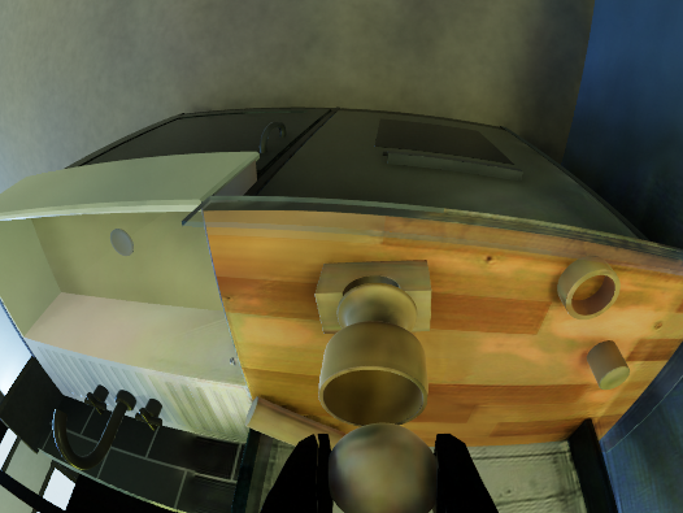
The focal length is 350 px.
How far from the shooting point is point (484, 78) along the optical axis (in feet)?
1.91

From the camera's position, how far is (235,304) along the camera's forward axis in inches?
9.11

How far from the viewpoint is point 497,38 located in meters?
0.53

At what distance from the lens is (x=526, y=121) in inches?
23.99

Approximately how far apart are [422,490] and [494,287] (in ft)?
0.46

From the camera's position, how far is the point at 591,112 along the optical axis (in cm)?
50.8

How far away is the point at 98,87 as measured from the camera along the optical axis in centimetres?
66.1

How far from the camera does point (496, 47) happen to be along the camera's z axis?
544 millimetres

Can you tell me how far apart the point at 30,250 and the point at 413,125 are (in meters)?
0.58

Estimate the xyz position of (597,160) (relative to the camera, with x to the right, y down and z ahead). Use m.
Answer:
(0.452, -0.190, 0.495)

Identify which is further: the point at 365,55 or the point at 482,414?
the point at 365,55

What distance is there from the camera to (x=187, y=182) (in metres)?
0.22

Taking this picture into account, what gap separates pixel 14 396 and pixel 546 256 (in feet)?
1.91

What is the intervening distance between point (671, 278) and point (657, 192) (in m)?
0.25

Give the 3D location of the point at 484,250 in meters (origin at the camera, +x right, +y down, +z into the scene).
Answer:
(0.081, -0.005, 0.187)

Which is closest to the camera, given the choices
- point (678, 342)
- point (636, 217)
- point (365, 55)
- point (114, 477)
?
point (678, 342)

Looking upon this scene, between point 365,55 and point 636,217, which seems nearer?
point 636,217
